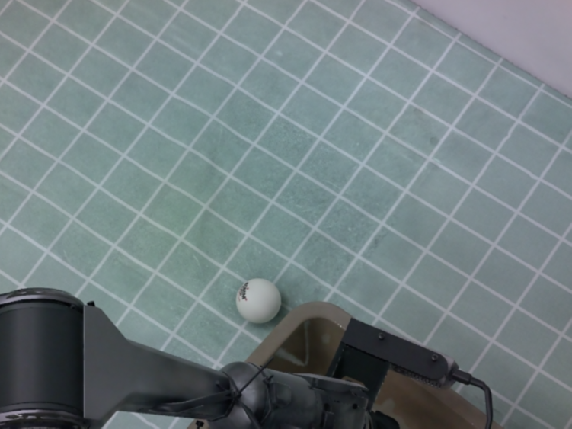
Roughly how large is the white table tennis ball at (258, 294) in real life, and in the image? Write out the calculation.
Real size ≈ 4.0 cm
Opposite edges: (258, 278), (258, 323)
Apparent size = 323 − 278 = 45 px
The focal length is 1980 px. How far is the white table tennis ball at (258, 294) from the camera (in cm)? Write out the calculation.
Depth = focal length × real size / apparent size = 1980 × 4.0 / 45 = 176.0 cm
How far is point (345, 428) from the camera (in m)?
1.45
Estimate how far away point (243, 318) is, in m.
1.79
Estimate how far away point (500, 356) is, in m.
1.76
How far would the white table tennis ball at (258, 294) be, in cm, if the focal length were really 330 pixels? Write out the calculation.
Depth = focal length × real size / apparent size = 330 × 4.0 / 45 = 29.3 cm
